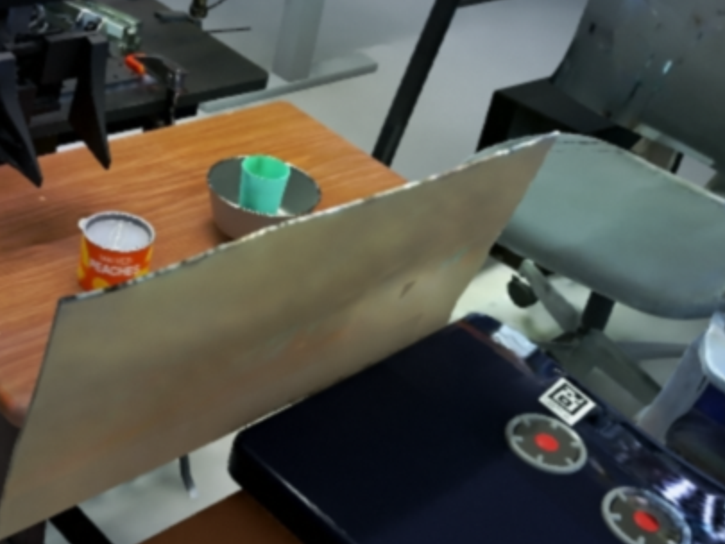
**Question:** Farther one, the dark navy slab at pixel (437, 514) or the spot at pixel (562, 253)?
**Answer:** spot at pixel (562, 253)

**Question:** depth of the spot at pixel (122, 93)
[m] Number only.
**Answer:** 1.47

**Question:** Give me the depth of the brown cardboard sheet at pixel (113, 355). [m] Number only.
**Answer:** 0.91

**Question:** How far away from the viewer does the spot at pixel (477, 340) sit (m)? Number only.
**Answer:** 1.36

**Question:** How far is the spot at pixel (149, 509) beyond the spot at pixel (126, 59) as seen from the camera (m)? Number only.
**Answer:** 0.44

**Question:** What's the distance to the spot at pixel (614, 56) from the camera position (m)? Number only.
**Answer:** 2.26

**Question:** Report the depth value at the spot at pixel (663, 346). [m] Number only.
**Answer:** 2.49

